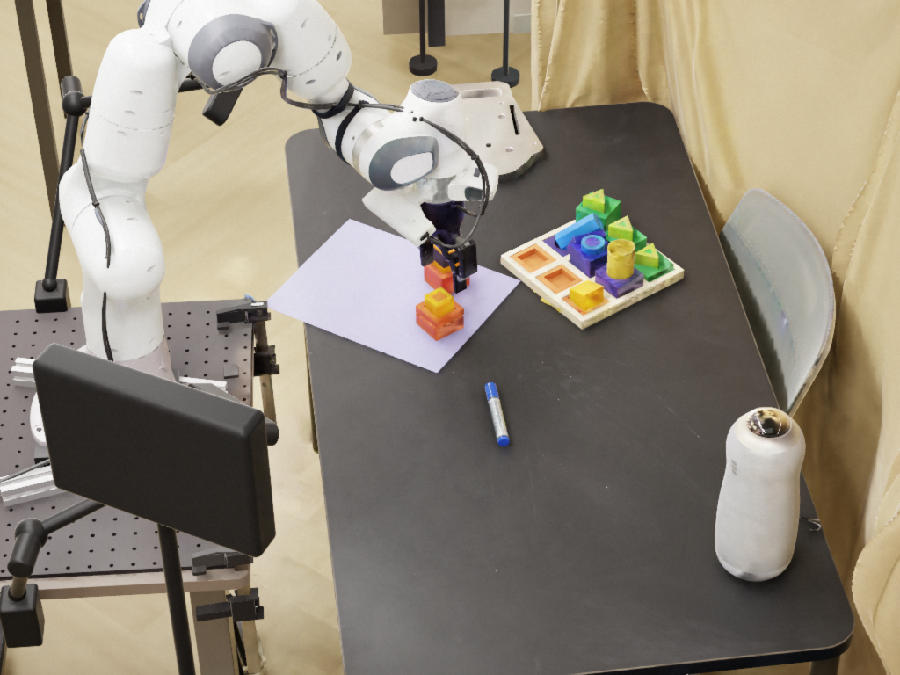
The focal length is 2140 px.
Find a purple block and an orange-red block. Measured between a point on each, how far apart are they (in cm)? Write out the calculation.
Purple block: pixel (626, 286), depth: about 338.4 cm
Orange-red block: pixel (423, 324), depth: about 335.2 cm
Offset in the image plane: about 32.6 cm
Depth offset = 338.4 - 335.2 = 3.2 cm
Total distance = sqrt(offset in the image plane^2 + depth offset^2) = sqrt(32.6^2 + 3.2^2) = 32.8 cm
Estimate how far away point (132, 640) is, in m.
3.838
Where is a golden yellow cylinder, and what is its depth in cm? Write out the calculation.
Position in the image: (626, 255)
Edge pixels: (621, 239), (621, 279)
Apparent span = 279 - 239 = 40 px
Actual span: about 6.4 cm
Depth = focal length * actual span / apparent span = 2140 * 6.4 / 40 = 342.4 cm
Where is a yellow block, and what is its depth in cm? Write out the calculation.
Position in the image: (579, 295)
Edge pixels: (572, 302), (603, 286)
Apparent span = sqrt((603 - 572)^2 + (302 - 286)^2) = 35 px
Actual span: about 5.7 cm
Depth = focal length * actual span / apparent span = 2140 * 5.7 / 35 = 348.5 cm
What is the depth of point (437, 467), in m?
3.130
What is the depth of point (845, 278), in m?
3.338
